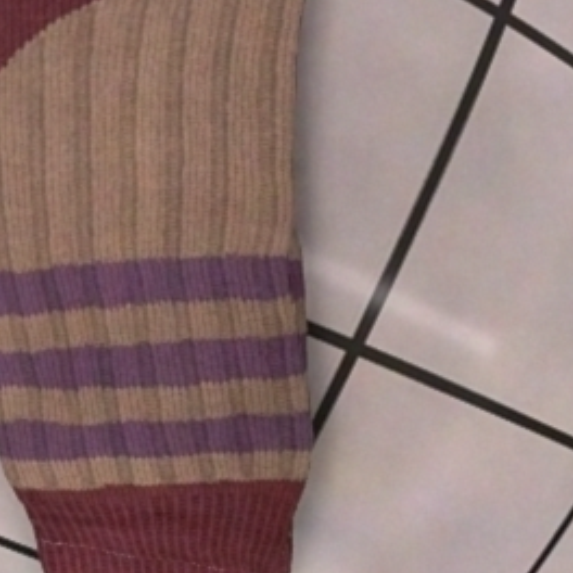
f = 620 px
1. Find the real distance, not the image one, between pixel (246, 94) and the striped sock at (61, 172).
2in
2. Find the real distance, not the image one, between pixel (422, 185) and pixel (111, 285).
3in
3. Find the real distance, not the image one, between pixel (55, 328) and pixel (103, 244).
1in
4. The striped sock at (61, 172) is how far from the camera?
5in
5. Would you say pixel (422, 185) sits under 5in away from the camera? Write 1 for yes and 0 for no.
0
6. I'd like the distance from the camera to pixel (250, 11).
5in
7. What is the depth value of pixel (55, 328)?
6in
